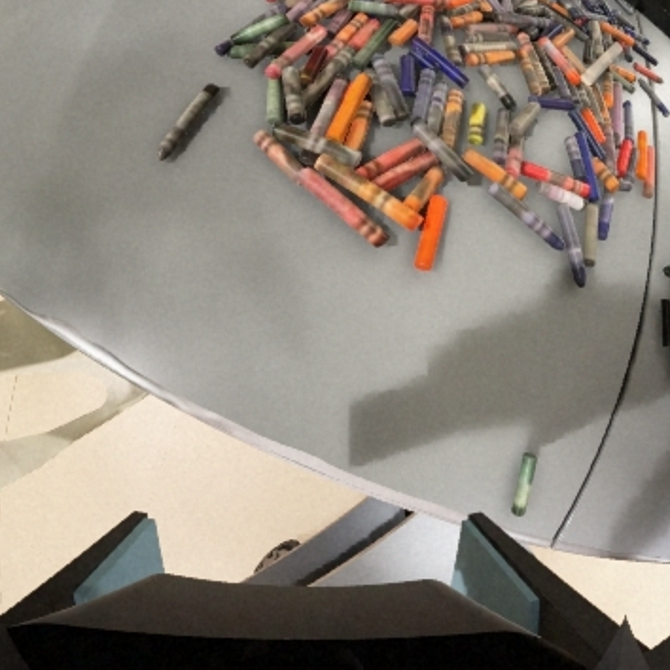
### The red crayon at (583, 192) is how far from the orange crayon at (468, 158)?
76 mm.

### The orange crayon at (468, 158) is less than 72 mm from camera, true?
No.

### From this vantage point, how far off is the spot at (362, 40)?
153 mm.

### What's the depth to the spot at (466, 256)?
163 mm.

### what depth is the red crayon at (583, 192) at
160 mm.

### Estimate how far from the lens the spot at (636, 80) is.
174 mm.

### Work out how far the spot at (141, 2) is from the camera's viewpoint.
153 mm.

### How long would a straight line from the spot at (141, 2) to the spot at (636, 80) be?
402 mm.

